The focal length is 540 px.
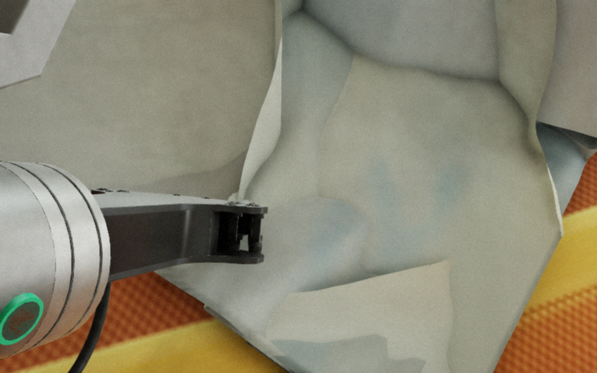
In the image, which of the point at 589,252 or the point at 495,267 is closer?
the point at 495,267

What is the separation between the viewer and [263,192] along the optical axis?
0.329 meters

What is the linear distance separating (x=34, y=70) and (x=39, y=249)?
0.155 feet

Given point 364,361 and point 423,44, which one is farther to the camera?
point 423,44

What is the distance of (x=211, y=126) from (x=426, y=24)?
15.3cm

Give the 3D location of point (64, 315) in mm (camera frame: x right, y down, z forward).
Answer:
(-66, 36, 152)

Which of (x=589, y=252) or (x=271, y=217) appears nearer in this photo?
(x=271, y=217)

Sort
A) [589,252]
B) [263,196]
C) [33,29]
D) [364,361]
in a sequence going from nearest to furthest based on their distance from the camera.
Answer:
[33,29] < [364,361] < [263,196] < [589,252]

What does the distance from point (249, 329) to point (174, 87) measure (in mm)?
177

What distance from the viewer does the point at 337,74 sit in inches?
14.67

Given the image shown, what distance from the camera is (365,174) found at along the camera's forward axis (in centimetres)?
33.5

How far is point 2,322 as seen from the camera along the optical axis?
12.8 cm

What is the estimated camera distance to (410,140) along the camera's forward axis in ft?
1.142

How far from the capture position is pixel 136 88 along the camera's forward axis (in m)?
0.367

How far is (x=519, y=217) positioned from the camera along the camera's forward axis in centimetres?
30.7

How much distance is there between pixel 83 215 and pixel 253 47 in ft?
0.841

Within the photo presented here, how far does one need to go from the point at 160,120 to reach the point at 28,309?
9.27 inches

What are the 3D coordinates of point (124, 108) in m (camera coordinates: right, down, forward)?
(-0.116, -0.052, 0.359)

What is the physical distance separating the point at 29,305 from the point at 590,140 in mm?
354

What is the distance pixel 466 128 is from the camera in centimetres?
33.9

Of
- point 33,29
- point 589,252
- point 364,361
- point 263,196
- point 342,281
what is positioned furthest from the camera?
point 589,252

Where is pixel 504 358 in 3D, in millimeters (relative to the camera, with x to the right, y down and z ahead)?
(118, 98, 308)

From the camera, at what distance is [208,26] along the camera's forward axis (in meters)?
0.391
